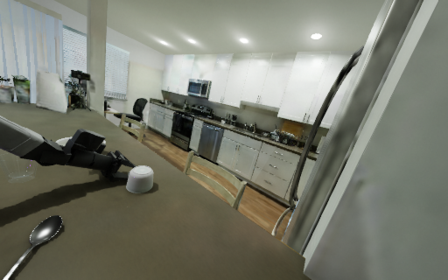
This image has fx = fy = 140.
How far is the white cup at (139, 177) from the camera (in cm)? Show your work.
True span: about 10.4 cm
Edge pixels: (139, 165), (139, 193)
Span in pixels = 193 - 165 = 28 px
Distance = focal length * true span / span in pixels = 140 * 10.4 / 28 = 52.0 cm
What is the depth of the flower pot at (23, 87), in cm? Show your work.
True span: about 24.4 cm
Edge pixels: (21, 75), (21, 104)
Span in pixels = 104 - 75 = 29 px
Distance = focal length * true span / span in pixels = 140 * 24.4 / 29 = 117.8 cm
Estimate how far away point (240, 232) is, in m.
0.449
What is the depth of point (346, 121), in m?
0.411
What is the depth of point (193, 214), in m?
0.474
